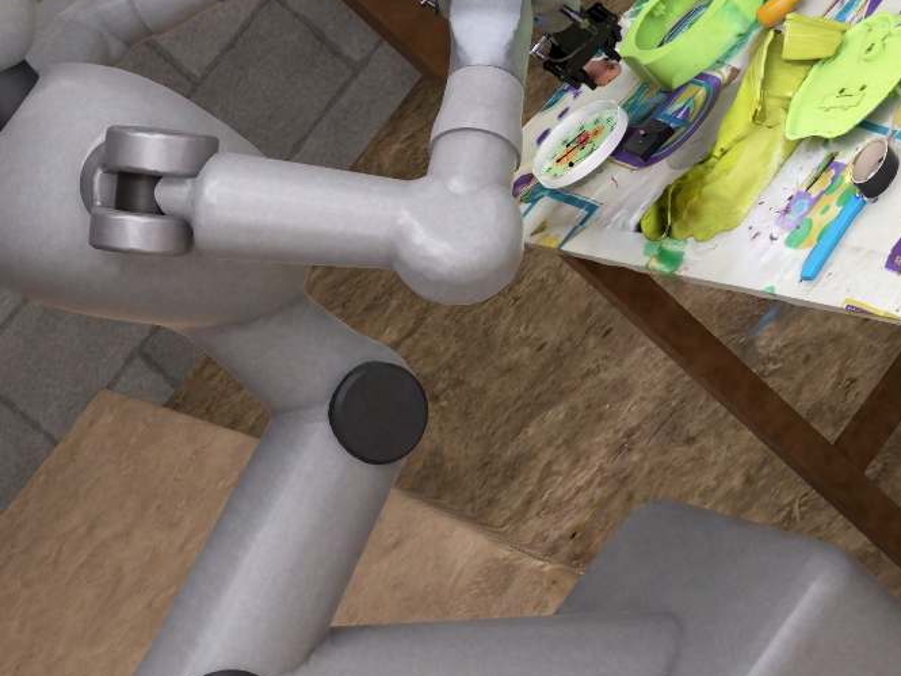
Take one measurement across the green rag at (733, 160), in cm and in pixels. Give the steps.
Physical size ≈ 27.3 cm
Endpoints: (678, 240), (832, 20)
Apparent size = √((832 − 678)² + (240 − 20)²) = 269 px
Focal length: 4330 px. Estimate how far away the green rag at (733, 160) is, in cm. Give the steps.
Depth = focal length × physical size / apparent size = 4330 × 27.3 / 269 = 439.4 cm
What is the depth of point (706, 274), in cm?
430.6
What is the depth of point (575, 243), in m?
4.564
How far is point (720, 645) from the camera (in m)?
4.483
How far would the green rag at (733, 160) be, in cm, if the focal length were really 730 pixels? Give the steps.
Depth = focal length × physical size / apparent size = 730 × 27.3 / 269 = 74.1 cm
